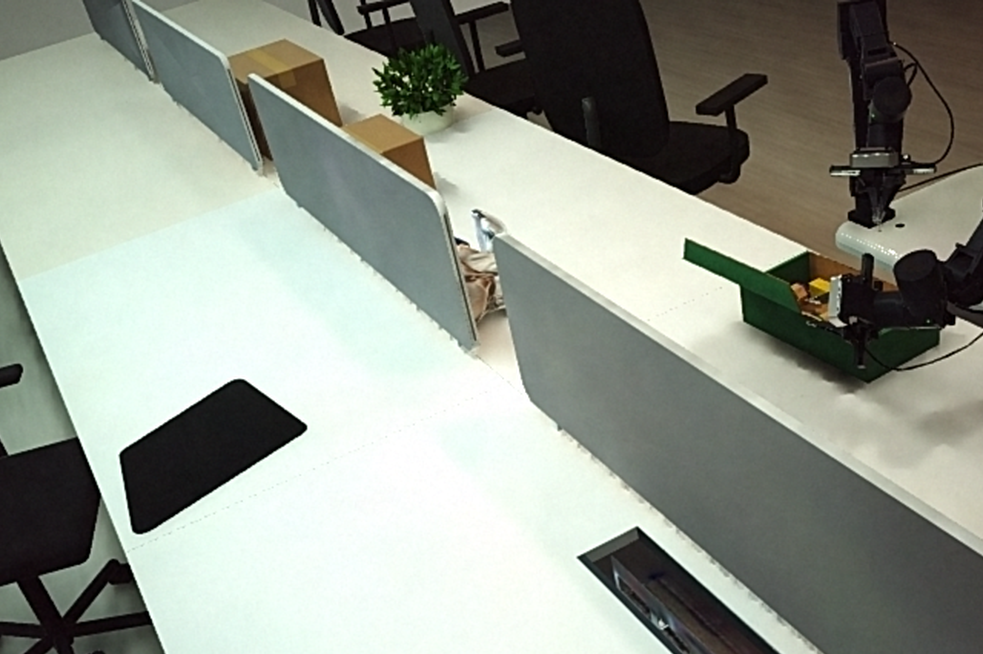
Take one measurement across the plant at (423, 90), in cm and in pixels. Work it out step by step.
True size ≈ 25.0 cm
Opposite edges: (402, 47), (443, 130)
Apparent size = √((443 − 402)² + (130 − 47)²) = 93 px
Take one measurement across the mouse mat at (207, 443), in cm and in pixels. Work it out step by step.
True size ≈ 32.8 cm
Opposite edges: (126, 497), (274, 401)
Apparent size = √((274 − 126)² + (497 − 401)²) = 176 px
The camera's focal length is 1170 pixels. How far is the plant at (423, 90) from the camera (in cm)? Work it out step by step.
Depth = focal length × true size / apparent size = 1170 × 25.0 / 93 = 314.5 cm
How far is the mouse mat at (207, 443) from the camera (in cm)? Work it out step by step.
Depth = focal length × true size / apparent size = 1170 × 32.8 / 176 = 218.0 cm
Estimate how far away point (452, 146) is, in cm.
323.2
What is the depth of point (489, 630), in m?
1.607
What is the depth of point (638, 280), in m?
2.377
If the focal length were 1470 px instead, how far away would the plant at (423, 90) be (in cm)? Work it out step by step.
Depth = focal length × true size / apparent size = 1470 × 25.0 / 93 = 395.2 cm
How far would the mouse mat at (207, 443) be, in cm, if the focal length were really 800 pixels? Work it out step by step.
Depth = focal length × true size / apparent size = 800 × 32.8 / 176 = 149.1 cm
